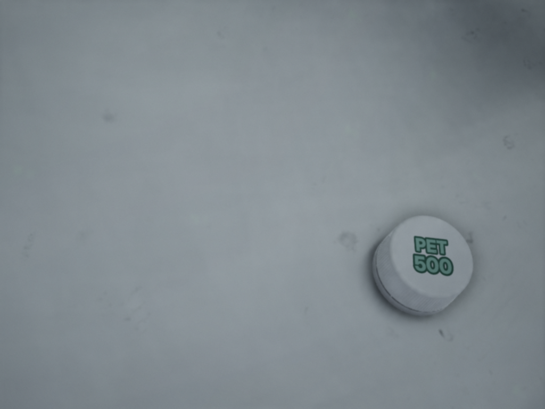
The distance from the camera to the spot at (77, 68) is 19 inches.
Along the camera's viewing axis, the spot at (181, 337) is 18 inches out.
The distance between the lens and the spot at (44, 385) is 17 inches.
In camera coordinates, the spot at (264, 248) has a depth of 19 inches.
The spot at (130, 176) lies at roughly 19 inches from the camera.
